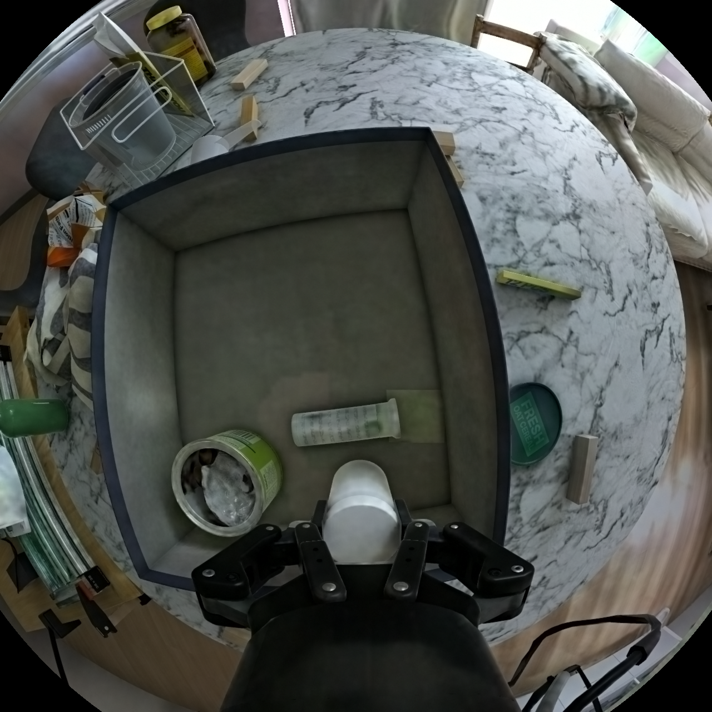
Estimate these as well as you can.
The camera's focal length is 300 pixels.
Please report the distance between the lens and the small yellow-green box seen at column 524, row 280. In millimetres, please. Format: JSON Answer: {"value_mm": 259}
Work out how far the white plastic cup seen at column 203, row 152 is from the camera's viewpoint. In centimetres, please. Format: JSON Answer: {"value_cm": 25.0}
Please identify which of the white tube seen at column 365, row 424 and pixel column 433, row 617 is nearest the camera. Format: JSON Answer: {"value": "pixel column 433, row 617"}
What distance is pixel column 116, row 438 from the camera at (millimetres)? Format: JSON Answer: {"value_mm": 176}
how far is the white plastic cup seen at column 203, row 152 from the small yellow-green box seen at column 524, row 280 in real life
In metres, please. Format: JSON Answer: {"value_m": 0.367}
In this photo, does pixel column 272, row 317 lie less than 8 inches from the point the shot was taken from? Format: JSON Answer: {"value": false}
